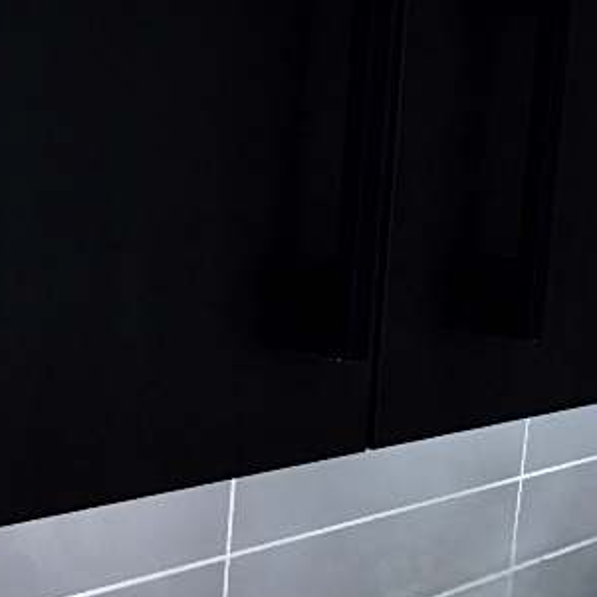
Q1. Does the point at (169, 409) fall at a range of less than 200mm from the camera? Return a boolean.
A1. False

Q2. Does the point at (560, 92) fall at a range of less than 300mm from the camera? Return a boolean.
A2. False

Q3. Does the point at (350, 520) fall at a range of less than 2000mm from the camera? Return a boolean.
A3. True

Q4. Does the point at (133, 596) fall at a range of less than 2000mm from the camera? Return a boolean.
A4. True

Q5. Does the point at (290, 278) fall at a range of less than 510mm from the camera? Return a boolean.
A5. True

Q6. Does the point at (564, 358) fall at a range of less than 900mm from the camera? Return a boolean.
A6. True

